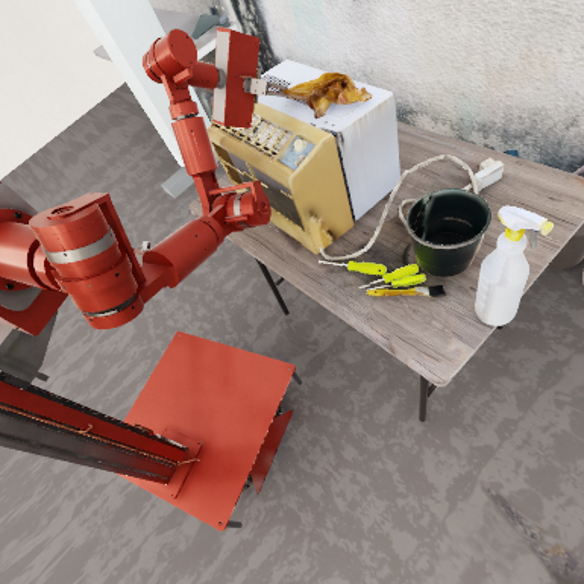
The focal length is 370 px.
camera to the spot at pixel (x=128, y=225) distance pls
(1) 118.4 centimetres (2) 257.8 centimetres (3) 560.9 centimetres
2

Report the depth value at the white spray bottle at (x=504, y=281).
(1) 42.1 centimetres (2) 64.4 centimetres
2

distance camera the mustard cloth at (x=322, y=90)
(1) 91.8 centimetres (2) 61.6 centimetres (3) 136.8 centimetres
1

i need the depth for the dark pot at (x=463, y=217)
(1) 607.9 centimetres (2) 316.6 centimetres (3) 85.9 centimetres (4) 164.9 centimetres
3

